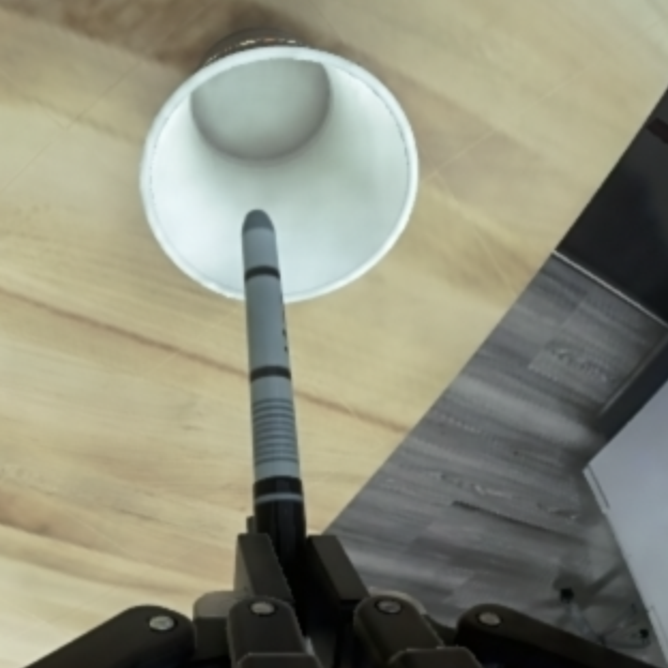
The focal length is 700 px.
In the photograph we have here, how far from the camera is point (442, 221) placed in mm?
357

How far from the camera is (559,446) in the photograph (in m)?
1.826

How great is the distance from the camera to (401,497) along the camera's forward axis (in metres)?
1.848

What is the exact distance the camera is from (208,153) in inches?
11.61

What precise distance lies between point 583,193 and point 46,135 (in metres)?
0.272

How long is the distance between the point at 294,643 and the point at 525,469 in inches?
73.30

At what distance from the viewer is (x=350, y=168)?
10.71 inches

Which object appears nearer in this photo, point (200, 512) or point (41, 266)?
point (41, 266)

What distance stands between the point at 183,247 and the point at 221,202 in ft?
0.167

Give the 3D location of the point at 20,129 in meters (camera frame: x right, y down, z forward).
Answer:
(-0.139, -0.097, 0.289)

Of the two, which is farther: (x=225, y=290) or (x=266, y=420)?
(x=225, y=290)

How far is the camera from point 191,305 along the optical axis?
36.2 cm

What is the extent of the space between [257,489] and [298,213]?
13.8cm

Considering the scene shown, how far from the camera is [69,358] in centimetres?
36.9

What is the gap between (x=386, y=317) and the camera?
1.271 feet

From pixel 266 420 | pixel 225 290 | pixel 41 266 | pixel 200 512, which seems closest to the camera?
pixel 266 420

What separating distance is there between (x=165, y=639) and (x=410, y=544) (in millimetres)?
1981

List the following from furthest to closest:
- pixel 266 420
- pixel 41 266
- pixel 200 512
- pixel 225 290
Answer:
pixel 200 512
pixel 41 266
pixel 225 290
pixel 266 420

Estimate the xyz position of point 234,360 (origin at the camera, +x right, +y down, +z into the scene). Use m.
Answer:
(-0.055, 0.015, 0.388)

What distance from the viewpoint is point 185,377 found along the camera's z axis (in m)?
0.390

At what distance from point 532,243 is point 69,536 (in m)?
0.362

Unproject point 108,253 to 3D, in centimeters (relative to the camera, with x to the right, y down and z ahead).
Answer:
(-11.1, -4.1, 33.6)
